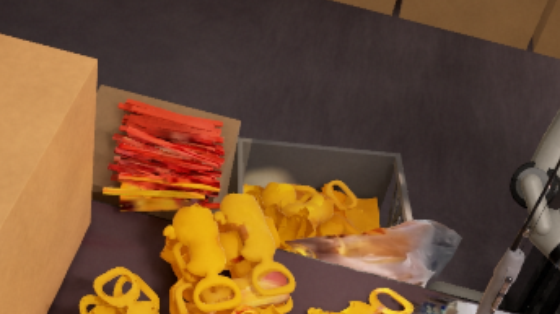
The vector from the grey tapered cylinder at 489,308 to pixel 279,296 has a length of 0.38 metres.
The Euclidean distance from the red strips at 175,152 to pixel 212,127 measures 0.12 metres.
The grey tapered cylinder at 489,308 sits 1.63 metres from the camera.
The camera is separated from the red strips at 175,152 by 1.93 metres.
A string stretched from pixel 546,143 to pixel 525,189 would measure 0.09 metres.
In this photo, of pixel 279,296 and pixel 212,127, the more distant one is pixel 212,127.
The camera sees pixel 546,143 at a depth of 1.65 metres.
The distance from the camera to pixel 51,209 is 1.50 metres.
